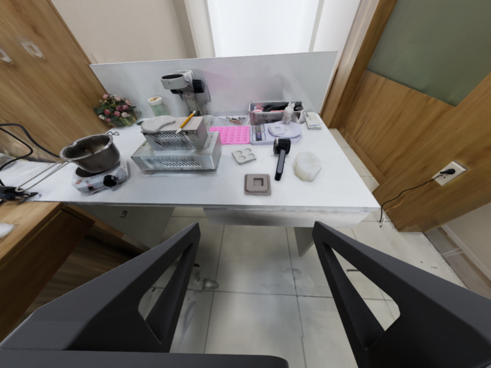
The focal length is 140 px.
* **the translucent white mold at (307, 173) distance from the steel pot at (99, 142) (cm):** 66.0
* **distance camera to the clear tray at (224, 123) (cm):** 67.9
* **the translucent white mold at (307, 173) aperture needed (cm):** 8.1
